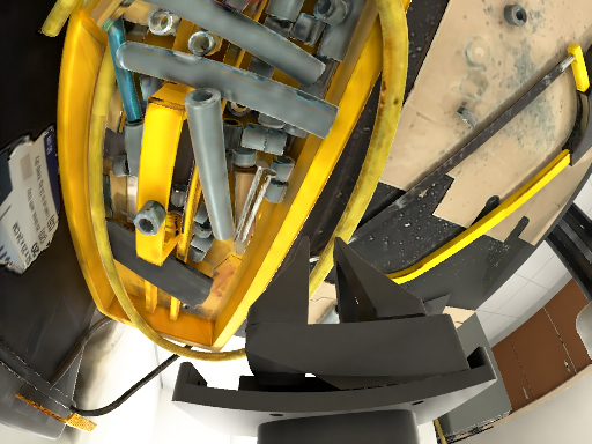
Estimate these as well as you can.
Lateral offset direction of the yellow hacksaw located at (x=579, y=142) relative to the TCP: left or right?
Confirmed: right.
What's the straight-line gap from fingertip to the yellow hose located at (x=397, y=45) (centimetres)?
About 12.0 centimetres.
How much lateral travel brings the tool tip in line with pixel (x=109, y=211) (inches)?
8.3 inches to the left, more or less.
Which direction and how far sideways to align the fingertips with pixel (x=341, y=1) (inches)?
Roughly 0.5 inches to the right.
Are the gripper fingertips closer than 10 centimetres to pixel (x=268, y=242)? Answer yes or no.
yes
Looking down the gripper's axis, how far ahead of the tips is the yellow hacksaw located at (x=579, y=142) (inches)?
Approx. 2.5 inches.
